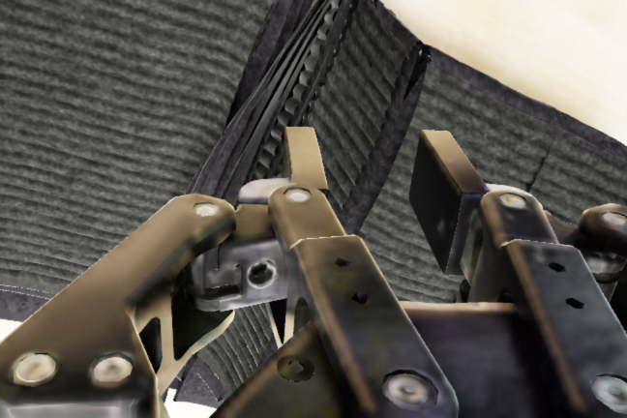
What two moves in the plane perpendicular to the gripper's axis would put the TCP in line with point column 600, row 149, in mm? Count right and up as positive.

(+113, -31)

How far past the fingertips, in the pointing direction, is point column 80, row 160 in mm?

101

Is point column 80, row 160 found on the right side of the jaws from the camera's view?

No.

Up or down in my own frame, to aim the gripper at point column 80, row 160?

down

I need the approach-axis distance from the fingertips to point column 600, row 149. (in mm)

77

